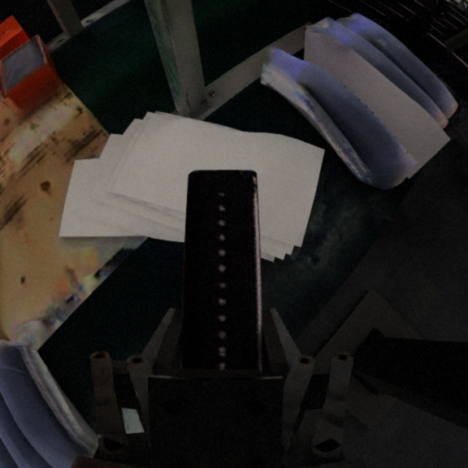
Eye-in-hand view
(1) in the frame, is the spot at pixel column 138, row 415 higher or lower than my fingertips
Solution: lower
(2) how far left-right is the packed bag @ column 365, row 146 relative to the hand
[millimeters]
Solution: 165 millimeters right
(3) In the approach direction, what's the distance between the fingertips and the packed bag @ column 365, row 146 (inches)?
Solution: 5 inches
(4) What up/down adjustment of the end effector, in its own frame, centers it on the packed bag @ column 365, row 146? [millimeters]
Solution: 139 millimeters up
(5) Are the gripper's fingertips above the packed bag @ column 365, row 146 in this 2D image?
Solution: no
